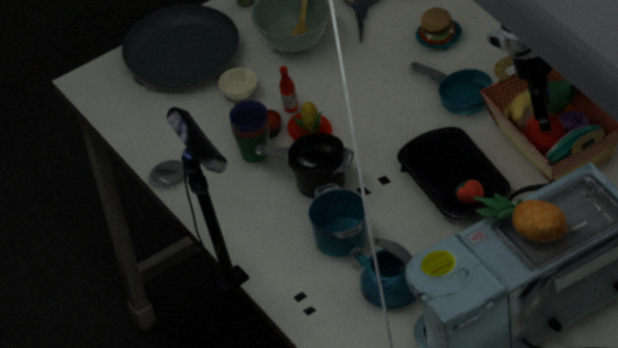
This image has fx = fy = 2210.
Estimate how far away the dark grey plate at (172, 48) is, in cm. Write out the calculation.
Real size ≈ 25.5 cm
Edges: (123, 58), (239, 35)
Size in pixels = sqrt((239 - 123)^2 + (58 - 35)^2) = 118 px
Depth = focal length * real size / size in pixels = 2210 * 25.5 / 118 = 477.6 cm
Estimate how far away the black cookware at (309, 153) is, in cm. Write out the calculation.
Real size ≈ 11.0 cm
Edges: (290, 160), (341, 143)
Size in pixels = sqrt((341 - 290)^2 + (160 - 143)^2) = 54 px
Depth = focal length * real size / size in pixels = 2210 * 11.0 / 54 = 450.2 cm
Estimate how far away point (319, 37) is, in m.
4.742
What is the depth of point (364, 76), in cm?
471.0
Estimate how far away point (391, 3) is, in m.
4.864
